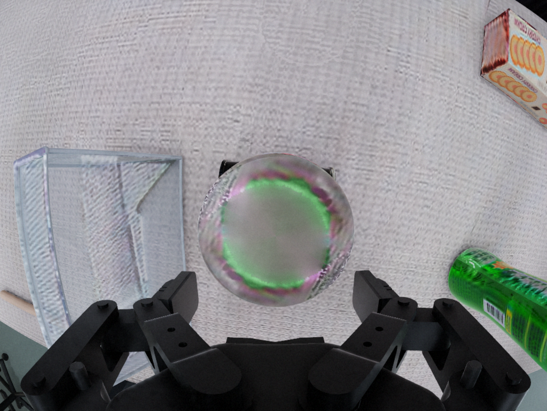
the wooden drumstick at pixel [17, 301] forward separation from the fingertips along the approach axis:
10 centimeters
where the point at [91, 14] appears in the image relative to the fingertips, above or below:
above
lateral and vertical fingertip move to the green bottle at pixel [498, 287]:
right: 20 centimeters, then down: 3 centimeters
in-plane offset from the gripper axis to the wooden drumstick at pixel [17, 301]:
left: 39 centimeters, then down: 12 centimeters
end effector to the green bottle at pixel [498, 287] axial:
3 centimeters
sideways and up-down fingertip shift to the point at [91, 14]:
left: 23 centimeters, then up: 27 centimeters
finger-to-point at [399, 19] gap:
29 centimeters
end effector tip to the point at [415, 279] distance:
20 centimeters
